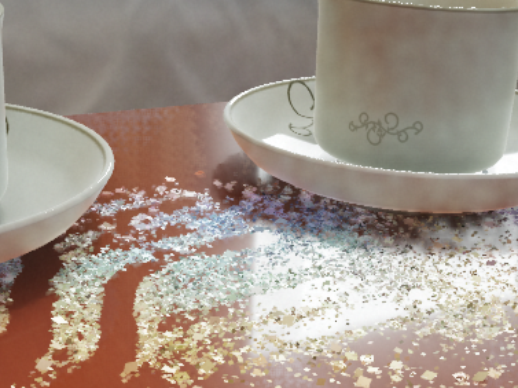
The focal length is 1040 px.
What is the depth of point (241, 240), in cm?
31.7
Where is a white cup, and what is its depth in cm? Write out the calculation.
Pixel: (397, 69)
Endpoints: (316, 69), (516, 83)
Apparent size = √((516 - 316)² + (83 - 69)²) = 200 px
Physical size ≈ 6.6 cm
Distance from the camera = focal length · physical size / apparent size = 1040 · 6.6 / 200 = 34.3 cm
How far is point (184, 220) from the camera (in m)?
0.328
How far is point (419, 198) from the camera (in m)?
0.308
